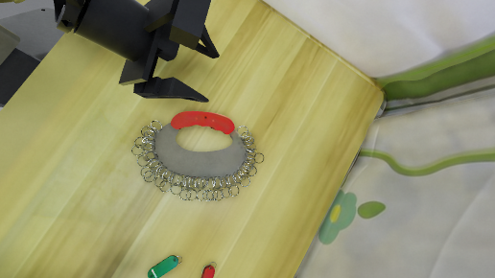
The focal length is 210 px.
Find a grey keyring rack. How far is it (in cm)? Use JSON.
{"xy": [162, 142], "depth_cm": 41.6}
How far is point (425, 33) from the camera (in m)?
0.325
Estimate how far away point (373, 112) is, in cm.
49.6
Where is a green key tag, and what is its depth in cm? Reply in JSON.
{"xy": [172, 260], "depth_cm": 40.1}
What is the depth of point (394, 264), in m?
0.275
